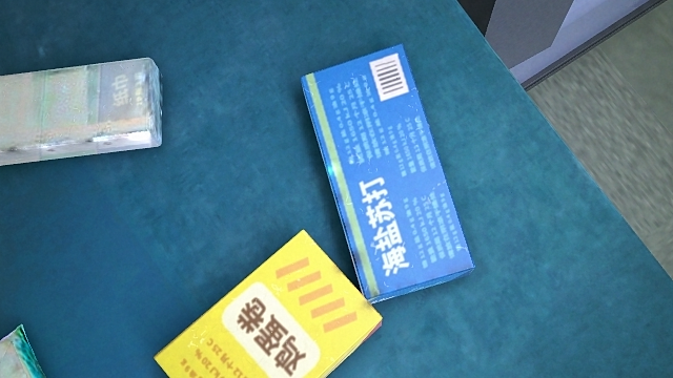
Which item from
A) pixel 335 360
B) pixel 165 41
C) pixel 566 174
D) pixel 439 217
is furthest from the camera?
pixel 165 41

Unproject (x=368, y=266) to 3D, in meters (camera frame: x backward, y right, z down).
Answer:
(-0.703, 0.028, 0.067)

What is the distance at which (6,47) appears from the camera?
81.9 cm

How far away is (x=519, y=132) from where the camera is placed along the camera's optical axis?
0.774m

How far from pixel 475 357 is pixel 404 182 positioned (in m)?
0.170

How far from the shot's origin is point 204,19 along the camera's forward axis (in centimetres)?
81.8

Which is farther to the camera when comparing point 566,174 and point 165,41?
point 165,41

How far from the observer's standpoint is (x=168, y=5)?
0.824 metres

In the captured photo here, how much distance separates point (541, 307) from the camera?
2.395ft

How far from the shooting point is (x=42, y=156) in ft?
2.530

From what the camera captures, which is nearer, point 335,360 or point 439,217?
point 335,360

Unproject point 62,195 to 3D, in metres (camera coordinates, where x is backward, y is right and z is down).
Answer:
(-0.776, -0.264, 0.007)

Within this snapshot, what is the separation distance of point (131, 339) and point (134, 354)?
14mm

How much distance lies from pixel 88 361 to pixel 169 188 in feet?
0.576

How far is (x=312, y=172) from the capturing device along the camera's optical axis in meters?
0.772

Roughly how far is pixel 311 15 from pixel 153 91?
0.179 meters

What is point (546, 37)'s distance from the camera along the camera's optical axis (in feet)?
3.616
